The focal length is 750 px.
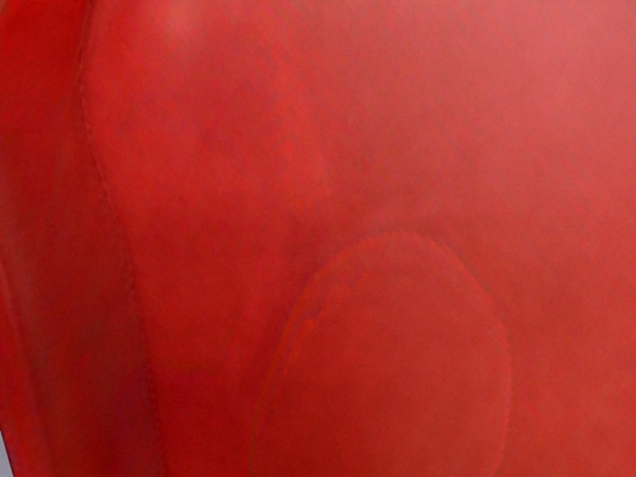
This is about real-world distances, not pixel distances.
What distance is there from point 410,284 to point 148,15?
6.8cm

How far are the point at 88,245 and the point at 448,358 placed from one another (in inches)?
2.79

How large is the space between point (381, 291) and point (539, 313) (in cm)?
3.0

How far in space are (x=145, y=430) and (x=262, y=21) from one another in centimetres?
8.1

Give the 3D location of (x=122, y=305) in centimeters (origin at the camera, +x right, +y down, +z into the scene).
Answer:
(-3.7, 1.3, 14.3)

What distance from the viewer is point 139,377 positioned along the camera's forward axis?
0.147m

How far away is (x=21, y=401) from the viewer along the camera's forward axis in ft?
0.439

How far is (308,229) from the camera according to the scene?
141mm

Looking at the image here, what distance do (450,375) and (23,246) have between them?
0.270ft

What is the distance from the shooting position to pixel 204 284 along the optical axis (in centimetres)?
14.4

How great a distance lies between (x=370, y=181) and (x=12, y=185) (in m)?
0.063

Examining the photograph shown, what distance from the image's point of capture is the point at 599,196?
13.7 cm

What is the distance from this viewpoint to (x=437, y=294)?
14.2 cm

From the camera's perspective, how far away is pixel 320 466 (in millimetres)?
151

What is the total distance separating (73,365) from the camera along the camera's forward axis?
0.138m

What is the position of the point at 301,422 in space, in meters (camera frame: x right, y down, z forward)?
(-0.003, 0.036, 0.149)

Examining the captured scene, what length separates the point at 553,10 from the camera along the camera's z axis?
0.131m

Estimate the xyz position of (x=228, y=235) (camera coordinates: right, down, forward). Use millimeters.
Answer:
(-17, -1, 141)
